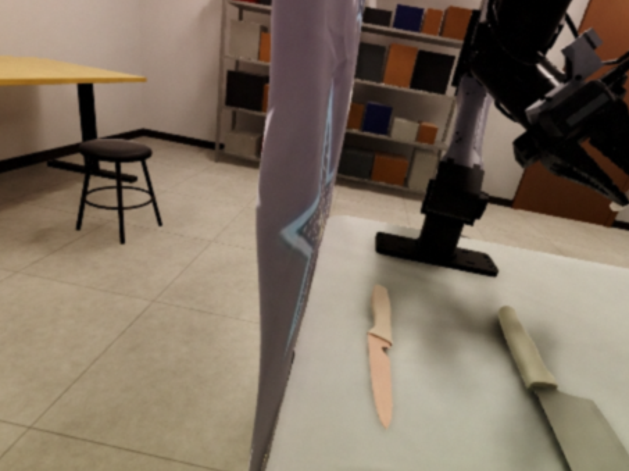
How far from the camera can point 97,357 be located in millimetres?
1273

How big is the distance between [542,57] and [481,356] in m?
0.31

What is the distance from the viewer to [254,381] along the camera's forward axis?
4.173 ft

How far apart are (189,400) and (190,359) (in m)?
0.18

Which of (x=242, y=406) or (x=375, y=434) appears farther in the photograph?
(x=242, y=406)

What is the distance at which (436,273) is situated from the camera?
1.856 feet

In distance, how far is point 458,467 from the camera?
28.2 cm

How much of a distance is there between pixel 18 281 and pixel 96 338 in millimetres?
520

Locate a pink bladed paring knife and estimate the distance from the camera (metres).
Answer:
(376,339), 0.394 metres

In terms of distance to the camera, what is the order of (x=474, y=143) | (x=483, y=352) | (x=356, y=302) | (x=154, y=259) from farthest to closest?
1. (x=154, y=259)
2. (x=474, y=143)
3. (x=356, y=302)
4. (x=483, y=352)

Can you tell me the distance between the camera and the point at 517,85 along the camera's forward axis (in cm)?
35.3

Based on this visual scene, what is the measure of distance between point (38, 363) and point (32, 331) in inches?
6.77

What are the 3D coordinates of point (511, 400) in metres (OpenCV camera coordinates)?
(0.189, 0.158, 0.350)

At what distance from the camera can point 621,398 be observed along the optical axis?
37.4 cm

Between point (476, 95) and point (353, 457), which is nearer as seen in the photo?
point (353, 457)

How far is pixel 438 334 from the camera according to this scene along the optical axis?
1.403 ft

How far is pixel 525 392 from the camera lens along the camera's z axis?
0.36 meters

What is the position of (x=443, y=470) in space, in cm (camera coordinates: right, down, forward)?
(9.7, 17.6, 27.9)
